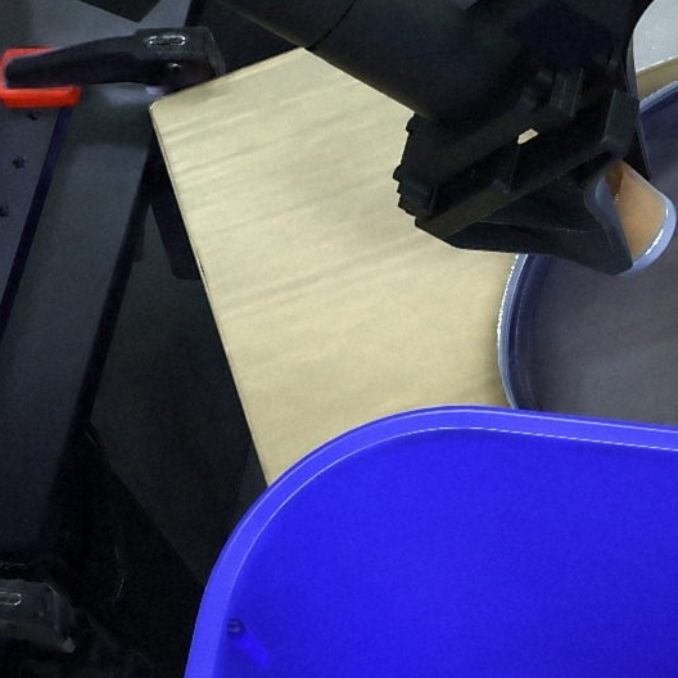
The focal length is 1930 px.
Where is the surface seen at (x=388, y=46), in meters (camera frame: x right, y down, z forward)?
(0.016, -0.092, 0.607)

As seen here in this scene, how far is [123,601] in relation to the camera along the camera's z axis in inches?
44.54

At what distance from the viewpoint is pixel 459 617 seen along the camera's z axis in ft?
1.775

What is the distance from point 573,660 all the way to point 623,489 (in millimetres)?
139

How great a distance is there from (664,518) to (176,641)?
31.88 inches

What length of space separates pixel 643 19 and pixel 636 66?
0.113ft

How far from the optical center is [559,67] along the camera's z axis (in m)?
0.598

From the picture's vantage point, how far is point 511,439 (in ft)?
1.450

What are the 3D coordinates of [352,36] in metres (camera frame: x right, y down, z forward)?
(0.004, -0.095, 0.605)

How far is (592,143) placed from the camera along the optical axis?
59.7 centimetres

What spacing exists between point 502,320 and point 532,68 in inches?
7.85

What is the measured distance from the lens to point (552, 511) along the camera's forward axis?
0.474 meters

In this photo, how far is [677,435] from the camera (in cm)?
43.2

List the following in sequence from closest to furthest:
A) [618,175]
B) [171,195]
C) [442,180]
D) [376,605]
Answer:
[376,605] → [442,180] → [618,175] → [171,195]

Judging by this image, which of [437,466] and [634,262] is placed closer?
[437,466]

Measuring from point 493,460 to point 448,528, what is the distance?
4.1 centimetres

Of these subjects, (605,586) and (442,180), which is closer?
(605,586)

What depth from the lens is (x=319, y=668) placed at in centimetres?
49.9

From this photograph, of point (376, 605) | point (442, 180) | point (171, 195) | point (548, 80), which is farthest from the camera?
point (171, 195)

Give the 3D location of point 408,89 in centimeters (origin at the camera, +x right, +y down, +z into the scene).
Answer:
(2.3, -8.0, 62.1)

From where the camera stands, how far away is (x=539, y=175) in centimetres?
62.0

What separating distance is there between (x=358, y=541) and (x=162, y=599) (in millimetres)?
740

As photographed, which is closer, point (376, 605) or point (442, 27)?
point (376, 605)
